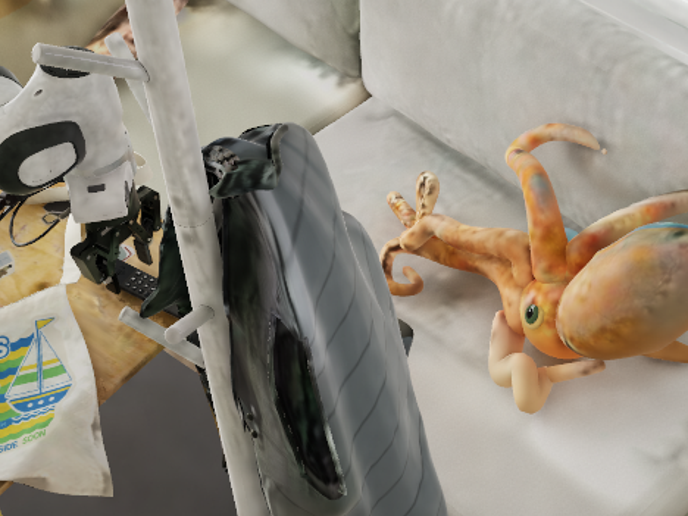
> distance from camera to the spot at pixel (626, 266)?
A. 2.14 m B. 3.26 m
A. 2.14 m
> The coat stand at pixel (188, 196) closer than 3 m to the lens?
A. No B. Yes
B. Yes
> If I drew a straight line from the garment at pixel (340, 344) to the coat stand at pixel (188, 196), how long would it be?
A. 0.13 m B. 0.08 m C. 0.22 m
C. 0.22 m
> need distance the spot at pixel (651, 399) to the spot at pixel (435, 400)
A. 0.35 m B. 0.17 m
A. 0.35 m
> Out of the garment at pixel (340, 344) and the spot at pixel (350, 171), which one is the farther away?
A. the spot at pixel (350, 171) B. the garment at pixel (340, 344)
A. the spot at pixel (350, 171)
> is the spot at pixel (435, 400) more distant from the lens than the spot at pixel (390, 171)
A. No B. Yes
A. No
